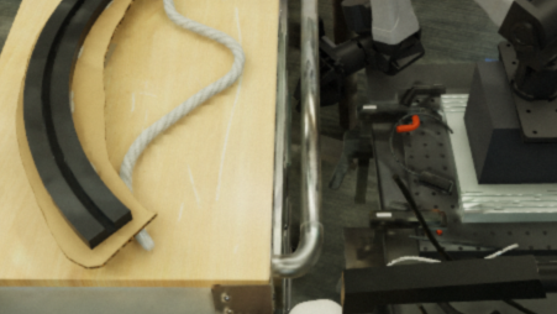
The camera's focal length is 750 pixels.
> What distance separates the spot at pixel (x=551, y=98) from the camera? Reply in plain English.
Its depth is about 41.4in.
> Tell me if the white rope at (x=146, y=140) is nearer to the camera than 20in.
no
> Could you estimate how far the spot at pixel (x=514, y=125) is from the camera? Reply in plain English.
I'd estimate 41.2in.
